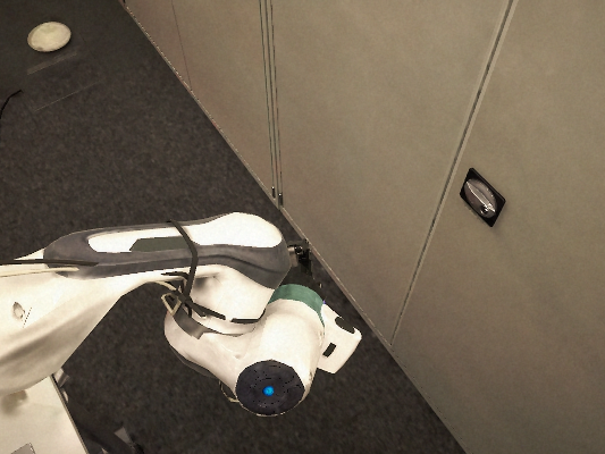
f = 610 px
Seen from the camera, of the point at (109,152) and the point at (363,117) the further one is the point at (109,152).
The estimated depth of the point at (104,167) from the camera is 2.34 m.
Along the camera's viewing axis, the point at (195,209) is 2.24 m out.
The estimated distance from the point at (195,209) to the point at (104,167) is 0.41 m.
The point at (540,288) has a depth from the camera of 1.06 m.
